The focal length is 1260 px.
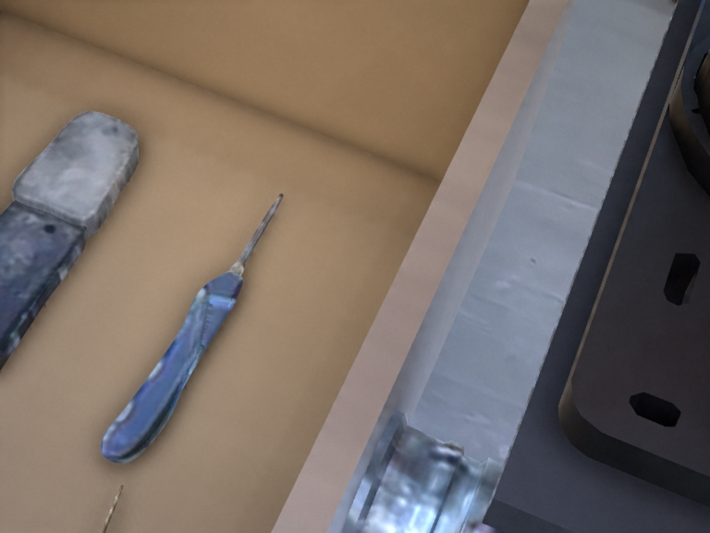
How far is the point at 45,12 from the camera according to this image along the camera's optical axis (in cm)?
58.1

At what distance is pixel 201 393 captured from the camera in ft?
1.582

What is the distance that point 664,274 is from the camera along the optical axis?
0.271 meters

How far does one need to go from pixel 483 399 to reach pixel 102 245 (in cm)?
89.3

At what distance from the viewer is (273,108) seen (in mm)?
570

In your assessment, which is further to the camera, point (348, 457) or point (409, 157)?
point (409, 157)

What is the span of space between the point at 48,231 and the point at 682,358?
1.030 ft

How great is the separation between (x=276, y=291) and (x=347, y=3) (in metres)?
0.120

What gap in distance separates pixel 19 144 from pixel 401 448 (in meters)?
0.261

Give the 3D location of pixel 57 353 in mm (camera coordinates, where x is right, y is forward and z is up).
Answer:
(-114, 485, -33)

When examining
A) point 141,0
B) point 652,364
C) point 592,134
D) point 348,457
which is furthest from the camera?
point 592,134

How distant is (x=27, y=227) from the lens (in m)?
0.506

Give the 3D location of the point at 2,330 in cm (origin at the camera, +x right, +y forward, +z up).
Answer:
(-13.3, 47.5, -2.4)

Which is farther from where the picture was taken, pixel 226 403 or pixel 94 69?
pixel 94 69

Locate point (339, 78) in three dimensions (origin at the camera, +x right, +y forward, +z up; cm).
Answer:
(-0.7, 54.0, 8.1)

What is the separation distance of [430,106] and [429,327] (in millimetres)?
171

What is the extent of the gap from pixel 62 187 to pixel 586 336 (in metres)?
0.309

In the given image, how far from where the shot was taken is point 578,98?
65.44 inches

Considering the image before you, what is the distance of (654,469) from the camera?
247 mm

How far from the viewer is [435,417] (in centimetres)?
134.2

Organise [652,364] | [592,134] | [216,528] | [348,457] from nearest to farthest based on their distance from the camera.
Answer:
1. [652,364]
2. [348,457]
3. [216,528]
4. [592,134]

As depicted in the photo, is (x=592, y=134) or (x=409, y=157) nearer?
(x=409, y=157)

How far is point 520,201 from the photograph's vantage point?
1541 millimetres
